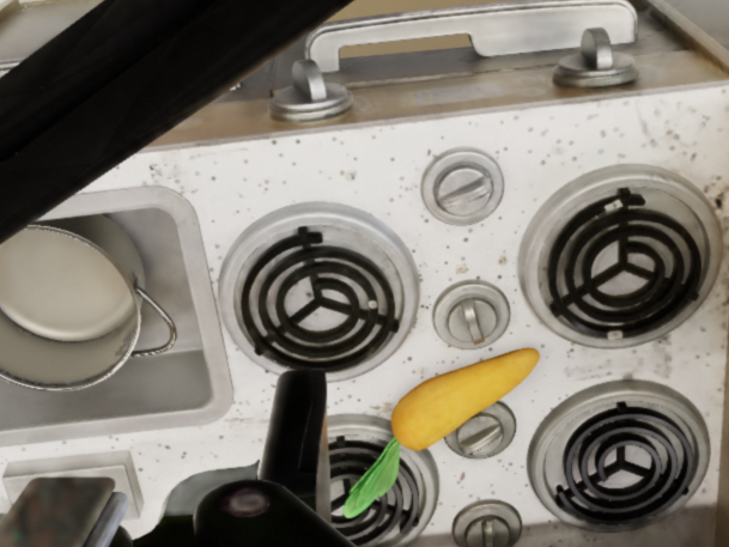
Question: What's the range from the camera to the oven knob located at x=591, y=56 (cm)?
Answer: 66.1

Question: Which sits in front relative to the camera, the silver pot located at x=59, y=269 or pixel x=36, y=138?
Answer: pixel x=36, y=138

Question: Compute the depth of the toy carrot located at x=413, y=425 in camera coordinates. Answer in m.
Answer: 0.693

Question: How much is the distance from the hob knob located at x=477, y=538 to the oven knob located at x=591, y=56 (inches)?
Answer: 14.4

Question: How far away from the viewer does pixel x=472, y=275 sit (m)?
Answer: 0.684

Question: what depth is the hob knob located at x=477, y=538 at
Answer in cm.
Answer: 77.5

